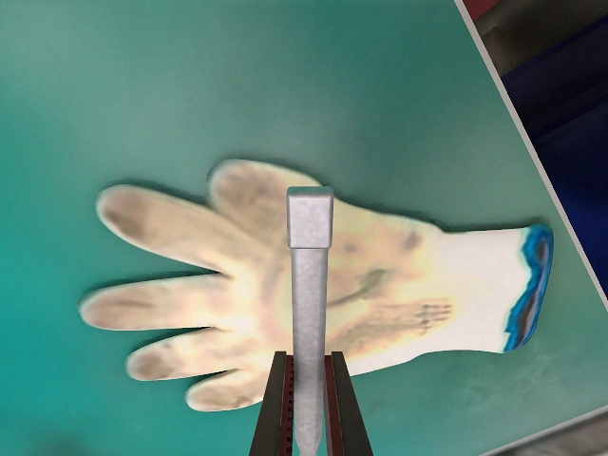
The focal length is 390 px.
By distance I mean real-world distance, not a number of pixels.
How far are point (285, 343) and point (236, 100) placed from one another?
0.121 metres

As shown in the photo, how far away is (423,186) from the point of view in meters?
0.168

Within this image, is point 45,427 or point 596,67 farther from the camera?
point 596,67

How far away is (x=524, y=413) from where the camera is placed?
0.789ft

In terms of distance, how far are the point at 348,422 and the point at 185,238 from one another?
10.0cm

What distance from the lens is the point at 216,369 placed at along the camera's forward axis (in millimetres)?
211

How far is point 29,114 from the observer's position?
153 millimetres

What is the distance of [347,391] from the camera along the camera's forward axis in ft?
0.430

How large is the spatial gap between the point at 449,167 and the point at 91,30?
14.8 centimetres

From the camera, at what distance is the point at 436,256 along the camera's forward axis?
17.4 centimetres

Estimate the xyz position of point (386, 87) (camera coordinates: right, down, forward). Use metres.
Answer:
(0.032, -0.054, 0.148)

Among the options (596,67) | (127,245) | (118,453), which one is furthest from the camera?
(596,67)

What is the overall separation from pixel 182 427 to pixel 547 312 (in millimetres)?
225

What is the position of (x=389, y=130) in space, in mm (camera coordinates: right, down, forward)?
(35, -39, 156)

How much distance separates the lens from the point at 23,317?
0.203 m

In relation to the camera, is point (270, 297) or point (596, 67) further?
point (596, 67)

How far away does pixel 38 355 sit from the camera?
21.6 cm
